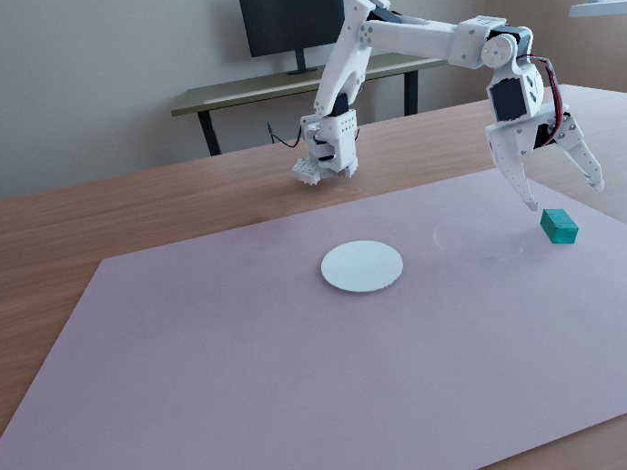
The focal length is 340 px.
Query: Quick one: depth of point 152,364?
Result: 299 millimeters
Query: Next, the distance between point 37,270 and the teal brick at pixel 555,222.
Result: 652 millimeters
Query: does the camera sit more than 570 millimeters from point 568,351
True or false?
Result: False
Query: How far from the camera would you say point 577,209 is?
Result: 401 millimeters
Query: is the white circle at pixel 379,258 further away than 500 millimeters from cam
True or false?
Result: False
